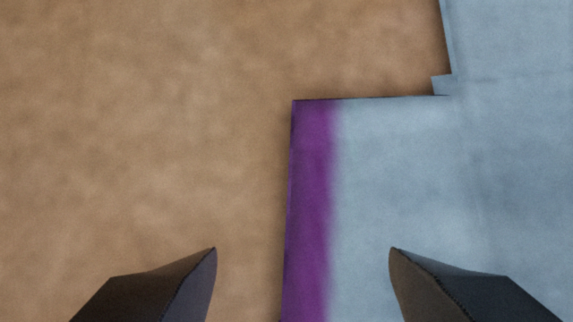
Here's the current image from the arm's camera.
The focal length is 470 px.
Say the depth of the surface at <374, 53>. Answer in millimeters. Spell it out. one hundred seventy millimetres
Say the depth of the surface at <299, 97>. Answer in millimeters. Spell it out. one hundred sixty-six millimetres
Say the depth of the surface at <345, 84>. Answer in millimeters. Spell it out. one hundred sixty-seven millimetres
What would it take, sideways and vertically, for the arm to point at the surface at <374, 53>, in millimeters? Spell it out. right: twenty-eight millimetres / up: fifty-two millimetres
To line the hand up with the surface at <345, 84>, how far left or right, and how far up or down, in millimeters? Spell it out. right: seventeen millimetres / up: forty millimetres
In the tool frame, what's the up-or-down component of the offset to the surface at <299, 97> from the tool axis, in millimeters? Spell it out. up: thirty-six millimetres
